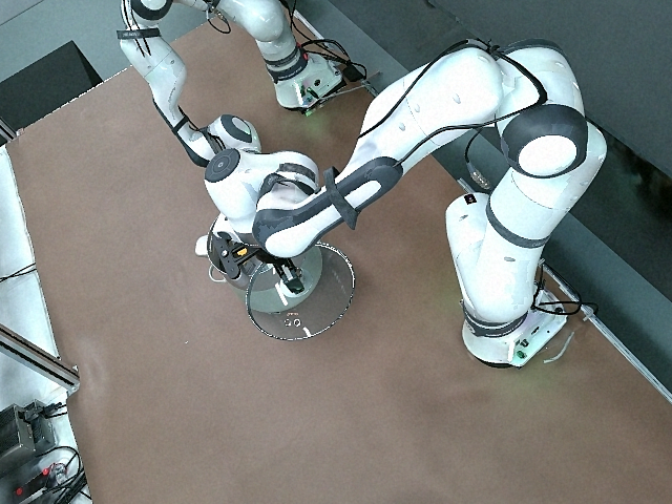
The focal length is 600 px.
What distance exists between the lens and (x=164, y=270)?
173.6 centimetres

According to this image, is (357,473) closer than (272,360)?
Yes

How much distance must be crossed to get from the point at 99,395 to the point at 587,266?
169.9cm

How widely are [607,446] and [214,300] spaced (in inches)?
39.24

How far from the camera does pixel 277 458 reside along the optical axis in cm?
134.9

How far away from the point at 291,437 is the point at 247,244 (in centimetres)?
54.2

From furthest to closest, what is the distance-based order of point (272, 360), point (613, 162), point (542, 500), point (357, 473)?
1. point (613, 162)
2. point (272, 360)
3. point (357, 473)
4. point (542, 500)

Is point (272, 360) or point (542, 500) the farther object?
point (272, 360)

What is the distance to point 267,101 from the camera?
201.9cm

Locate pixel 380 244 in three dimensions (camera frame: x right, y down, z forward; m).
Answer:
(0.117, -0.021, 1.588)

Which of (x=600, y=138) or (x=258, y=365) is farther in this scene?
(x=258, y=365)

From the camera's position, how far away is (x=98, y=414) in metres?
1.530

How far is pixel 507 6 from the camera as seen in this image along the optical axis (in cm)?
195.8

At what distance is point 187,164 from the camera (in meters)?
1.956

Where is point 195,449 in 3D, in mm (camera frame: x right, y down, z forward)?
(-333, 470, 1410)

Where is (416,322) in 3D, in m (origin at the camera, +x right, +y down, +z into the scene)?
(0.191, 0.169, 1.440)

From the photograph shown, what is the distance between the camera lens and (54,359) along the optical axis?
1516mm

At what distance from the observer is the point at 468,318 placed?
4.075 ft

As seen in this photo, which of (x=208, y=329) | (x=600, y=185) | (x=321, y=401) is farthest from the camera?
(x=600, y=185)

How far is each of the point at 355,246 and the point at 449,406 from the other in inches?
19.58

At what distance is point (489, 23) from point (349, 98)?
24.04 inches

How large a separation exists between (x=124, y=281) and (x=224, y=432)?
600 millimetres

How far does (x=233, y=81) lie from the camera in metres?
2.126
